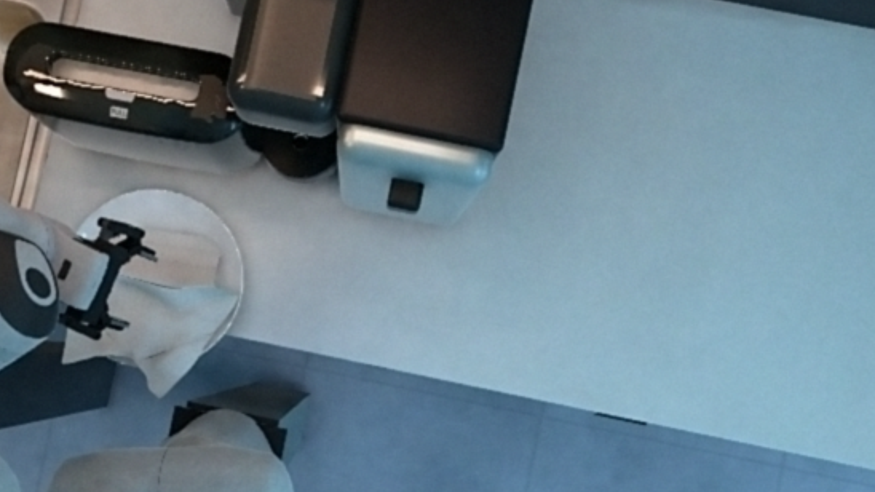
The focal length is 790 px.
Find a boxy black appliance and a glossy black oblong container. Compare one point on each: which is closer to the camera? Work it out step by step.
Boxy black appliance: at (411, 24), depth: about 83.8 cm
Glossy black oblong container: at (101, 112), depth: about 97.3 cm
Compare the depths: 83.8 < 97.3
Answer: boxy black appliance
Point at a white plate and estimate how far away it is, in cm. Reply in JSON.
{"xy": [189, 222], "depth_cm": 113.6}
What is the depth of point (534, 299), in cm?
113.2
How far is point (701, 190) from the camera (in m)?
1.132
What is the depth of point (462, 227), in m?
1.139
